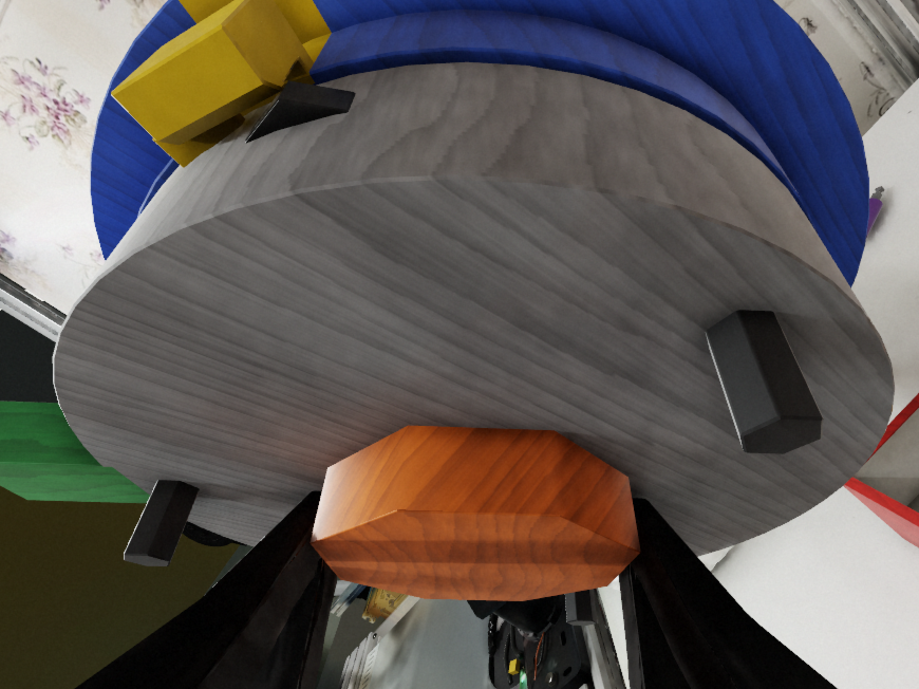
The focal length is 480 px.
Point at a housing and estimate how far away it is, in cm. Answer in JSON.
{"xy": [616, 255], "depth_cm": 5.2}
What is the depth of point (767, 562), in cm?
35.9
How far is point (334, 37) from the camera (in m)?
0.07
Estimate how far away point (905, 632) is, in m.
0.27
